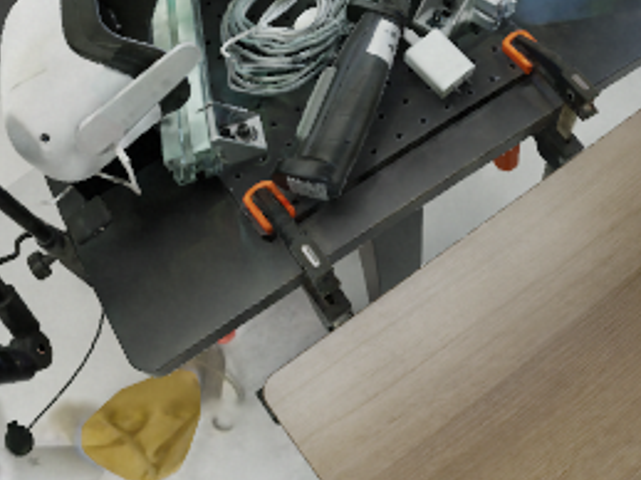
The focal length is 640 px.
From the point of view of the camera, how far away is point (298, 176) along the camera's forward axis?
46.3 cm

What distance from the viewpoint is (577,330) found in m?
0.447

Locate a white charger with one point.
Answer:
[429,53]

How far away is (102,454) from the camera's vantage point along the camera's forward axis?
114.3cm

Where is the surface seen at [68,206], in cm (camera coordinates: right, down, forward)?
(-23.0, -3.3, 54.9)

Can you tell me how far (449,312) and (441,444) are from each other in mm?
99

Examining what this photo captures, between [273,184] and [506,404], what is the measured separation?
245 mm

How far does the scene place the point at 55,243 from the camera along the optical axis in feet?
1.661

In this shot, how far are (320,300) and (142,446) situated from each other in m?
0.780

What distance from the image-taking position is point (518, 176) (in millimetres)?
1290

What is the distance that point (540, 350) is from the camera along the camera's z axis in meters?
0.445

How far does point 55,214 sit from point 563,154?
1.207 m

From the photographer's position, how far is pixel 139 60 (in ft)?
1.337

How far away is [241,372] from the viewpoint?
1.197 m

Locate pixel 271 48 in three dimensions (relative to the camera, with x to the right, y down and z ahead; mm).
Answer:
(-46, -172, 552)

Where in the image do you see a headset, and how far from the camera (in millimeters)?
(85, 63), 404 millimeters

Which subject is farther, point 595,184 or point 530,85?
point 530,85

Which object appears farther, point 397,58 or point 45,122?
point 397,58
